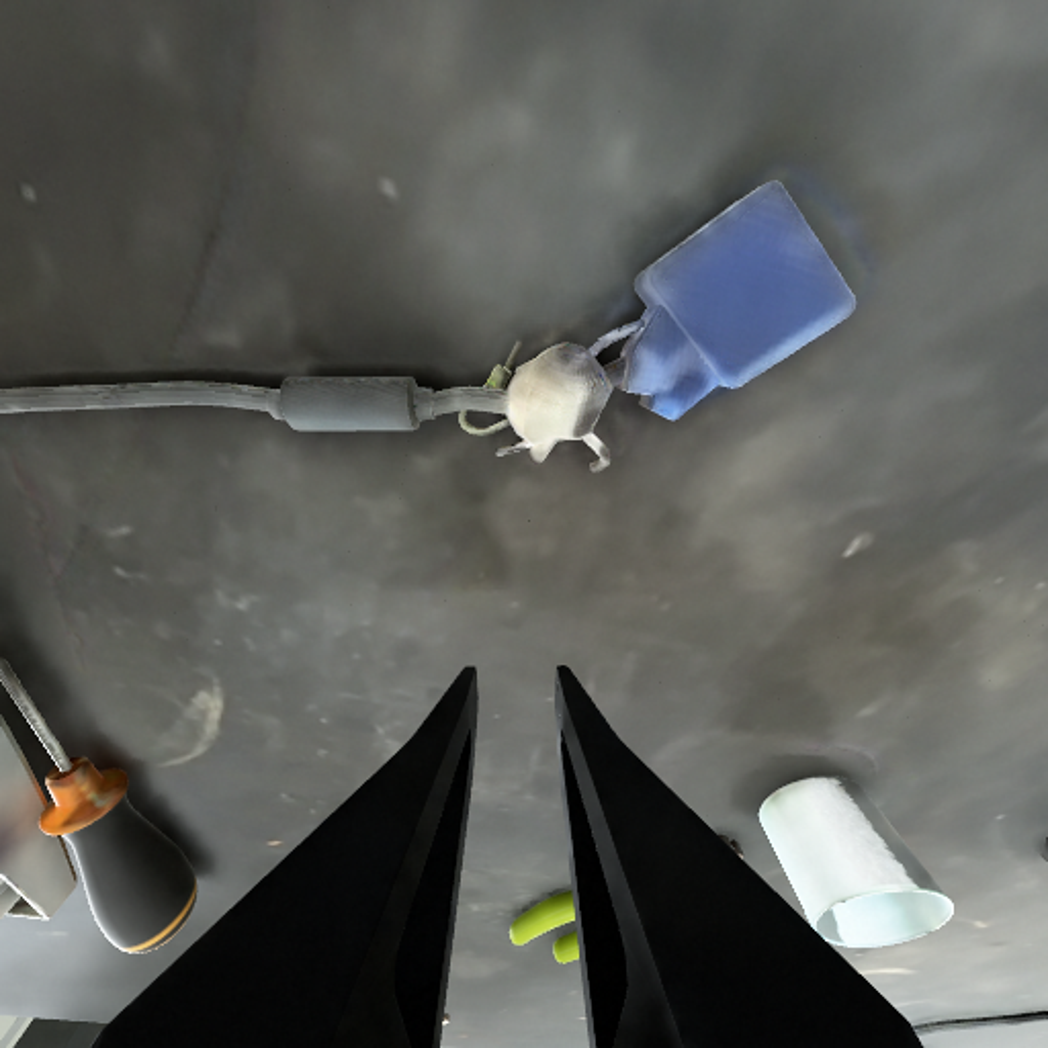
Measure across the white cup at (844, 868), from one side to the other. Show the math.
True size ≈ 5.0 cm
Opposite edges: (800, 903), (894, 830)
Apparent size = √((894 − 800)² + (903 − 830)²) = 119 px
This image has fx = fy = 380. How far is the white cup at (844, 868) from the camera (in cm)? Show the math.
Distance = focal length × true size / apparent size = 380 × 5.0 / 119 = 16.0 cm
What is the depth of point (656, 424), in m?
0.107
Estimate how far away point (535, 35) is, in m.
0.074
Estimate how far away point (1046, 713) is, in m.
0.163
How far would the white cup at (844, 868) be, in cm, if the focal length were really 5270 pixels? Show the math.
Distance = focal length × true size / apparent size = 5270 × 5.0 / 119 = 221.4 cm
